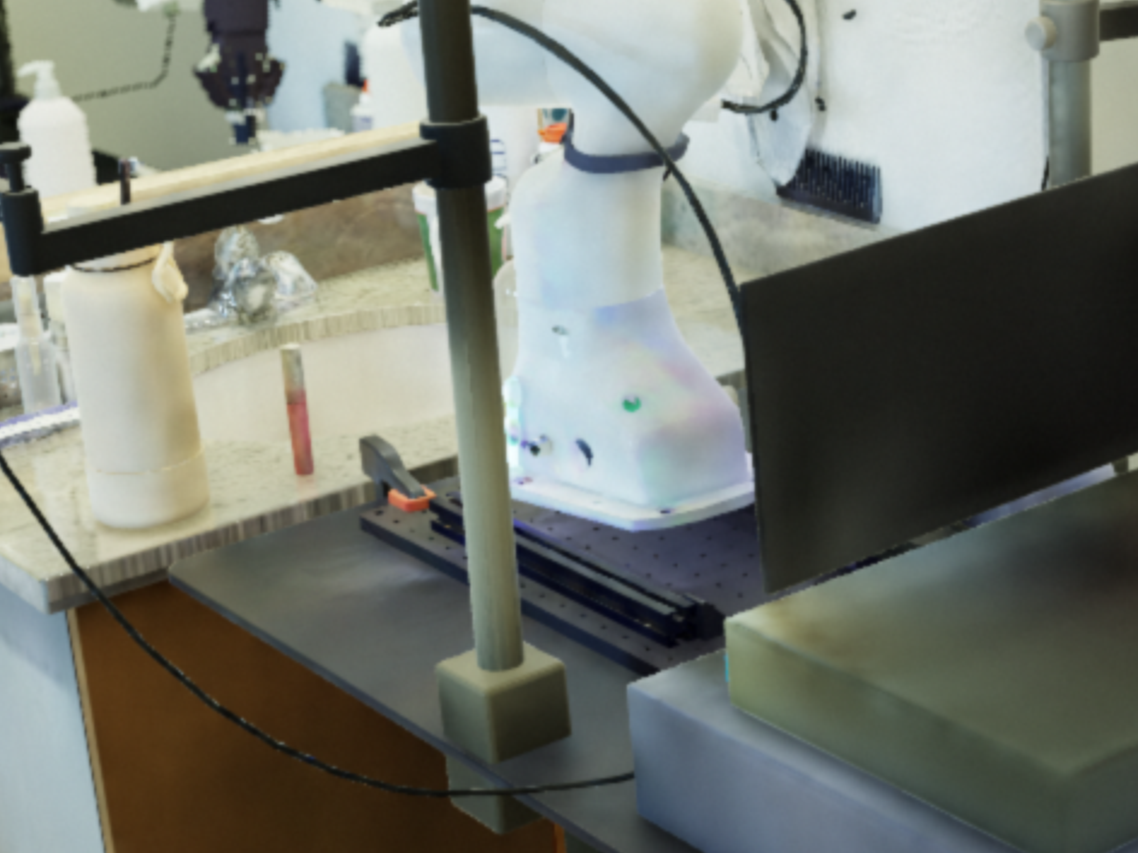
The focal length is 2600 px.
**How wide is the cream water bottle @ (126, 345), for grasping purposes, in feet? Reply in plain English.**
The real-world width of the cream water bottle @ (126, 345) is close to 0.3 feet.

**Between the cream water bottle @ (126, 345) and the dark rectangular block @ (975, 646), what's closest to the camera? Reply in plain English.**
Looking at the cream water bottle @ (126, 345) and the dark rectangular block @ (975, 646), what sits nearer the lens is the dark rectangular block.

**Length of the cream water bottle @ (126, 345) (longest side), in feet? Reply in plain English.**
Judging from the image, the cream water bottle @ (126, 345) is about 0.7 feet long.

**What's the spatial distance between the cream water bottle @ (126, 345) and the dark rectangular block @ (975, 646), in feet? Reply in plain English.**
The vector from the cream water bottle @ (126, 345) to the dark rectangular block @ (975, 646) has a length of 2.8 feet.

